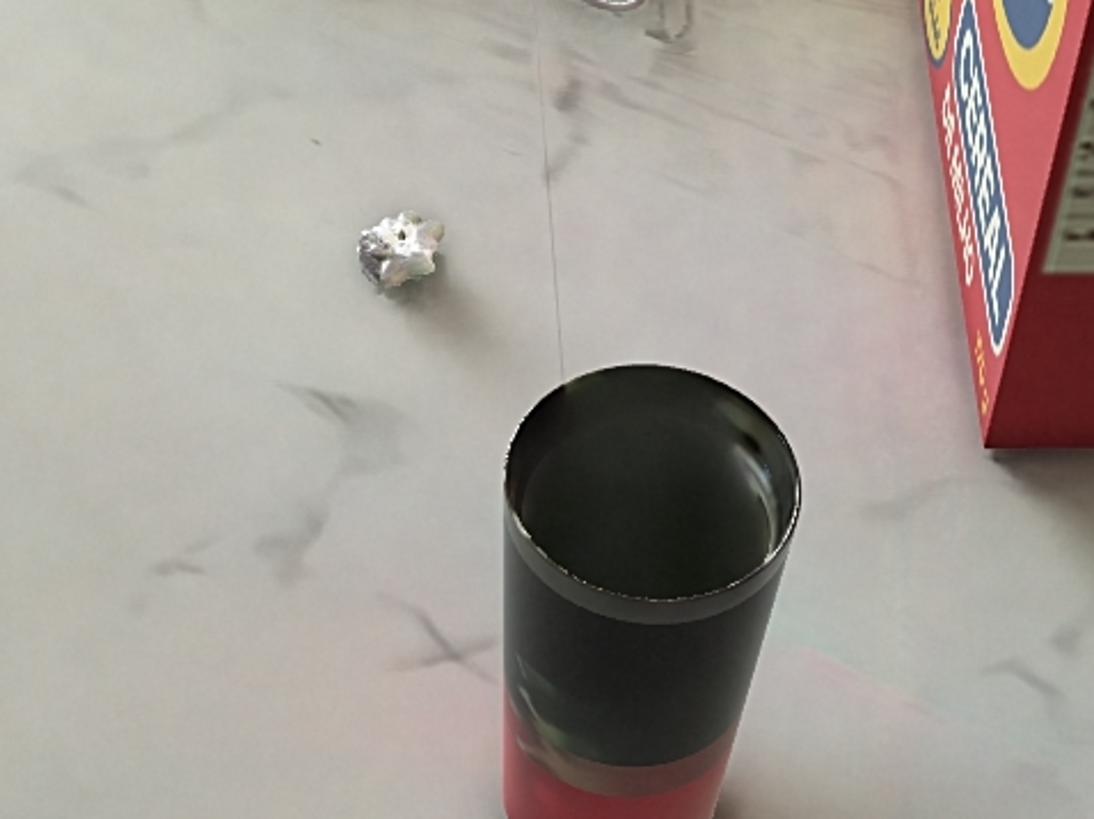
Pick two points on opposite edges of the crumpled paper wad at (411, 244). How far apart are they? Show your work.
Physical size ≈ 2.9 cm
Edges: (359, 260), (443, 235)
Size in pixels = sqrt((443 - 359)^2 + (260 - 235)^2) = 88 px
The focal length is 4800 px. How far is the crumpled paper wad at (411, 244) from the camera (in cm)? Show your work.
Distance from the camera = focal length * physical size / size in pixels = 4800 * 2.9 / 88 = 158.2 cm
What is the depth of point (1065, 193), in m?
1.485
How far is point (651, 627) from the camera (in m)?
1.347
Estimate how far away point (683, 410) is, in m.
1.394
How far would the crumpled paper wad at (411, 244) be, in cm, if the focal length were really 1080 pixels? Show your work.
Distance from the camera = focal length * physical size / size in pixels = 1080 * 2.9 / 88 = 35.6 cm
